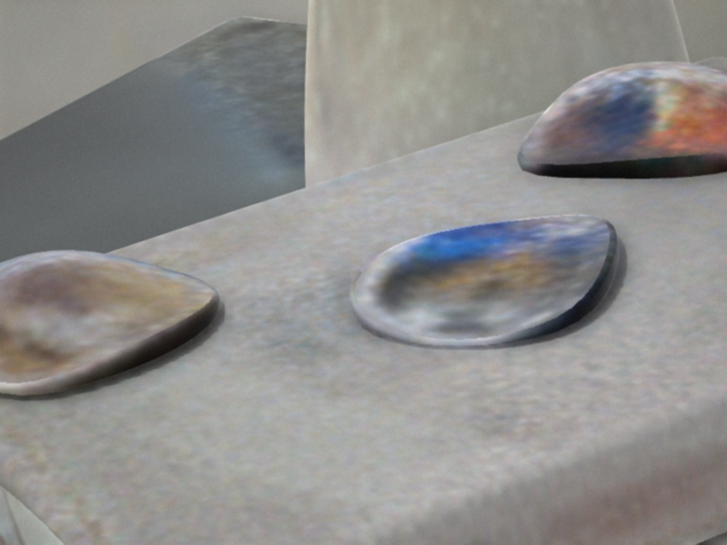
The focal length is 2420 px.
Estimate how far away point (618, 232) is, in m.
0.54
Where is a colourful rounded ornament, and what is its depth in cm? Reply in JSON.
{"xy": [687, 98], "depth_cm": 58.6}
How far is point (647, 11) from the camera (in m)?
0.70
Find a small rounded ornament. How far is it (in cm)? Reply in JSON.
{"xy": [489, 273], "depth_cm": 52.3}
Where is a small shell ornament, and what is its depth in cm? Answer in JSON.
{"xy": [118, 303], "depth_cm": 52.4}
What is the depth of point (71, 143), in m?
0.85
